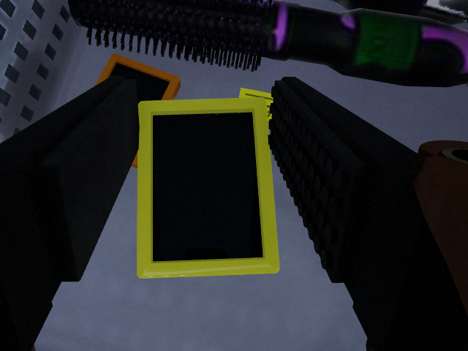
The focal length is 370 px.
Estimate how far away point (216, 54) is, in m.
0.187
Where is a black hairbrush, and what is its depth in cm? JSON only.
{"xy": [239, 31], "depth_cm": 18.2}
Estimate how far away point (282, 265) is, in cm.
17.8
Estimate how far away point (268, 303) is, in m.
0.172
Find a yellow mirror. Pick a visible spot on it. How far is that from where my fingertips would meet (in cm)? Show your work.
Where the fingertips would meet: pixel (203, 113), depth ≈ 11.0 cm
Yellow mirror: pixel (217, 148), depth ≈ 11.1 cm
Forward = object depth - fingertip depth = 11.1 - 11.0 = 0.1 cm
Right of the fingertips ≈ 0.4 cm
Down from the fingertips ≈ 1.0 cm
Straight-line distance = √(forward² + right² + down²) = √(0.1² + 0.4² + 1.0²) = 1.1 cm
